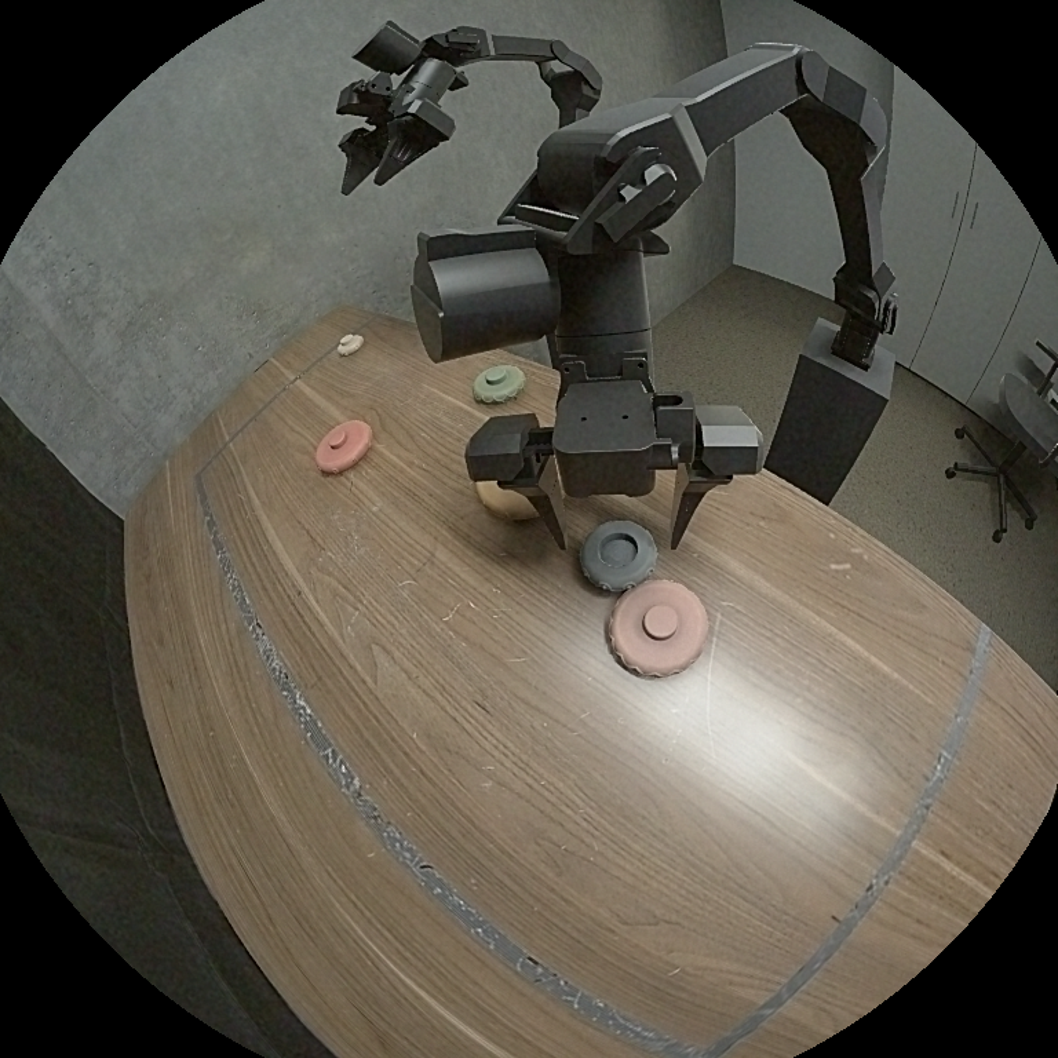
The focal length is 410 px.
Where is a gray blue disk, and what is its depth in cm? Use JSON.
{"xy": [606, 562], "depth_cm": 31.8}
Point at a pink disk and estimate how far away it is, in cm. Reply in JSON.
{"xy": [671, 613], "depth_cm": 27.8}
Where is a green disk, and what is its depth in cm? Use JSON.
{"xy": [496, 378], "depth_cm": 45.8}
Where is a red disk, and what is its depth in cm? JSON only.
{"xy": [340, 458], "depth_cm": 45.9}
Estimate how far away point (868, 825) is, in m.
0.171
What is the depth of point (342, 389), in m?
0.580
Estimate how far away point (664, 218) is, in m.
0.154
